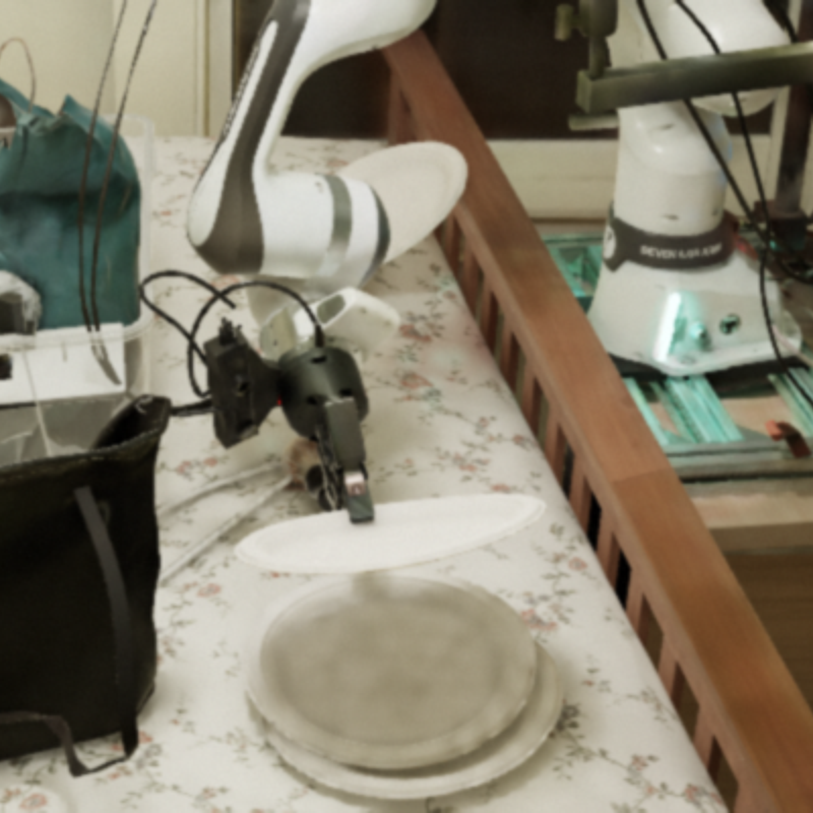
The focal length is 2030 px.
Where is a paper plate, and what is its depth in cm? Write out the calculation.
Location: (474, 525)
Edges: (235, 556), (540, 517)
Span in pixels = sqrt((540 - 235)^2 + (556 - 517)^2) = 307 px
Actual span: about 24.2 cm
Depth = focal length * actual span / span in pixels = 2030 * 24.2 / 307 = 160.0 cm
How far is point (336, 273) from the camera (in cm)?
185.5
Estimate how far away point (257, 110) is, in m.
1.774
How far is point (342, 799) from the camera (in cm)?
164.1
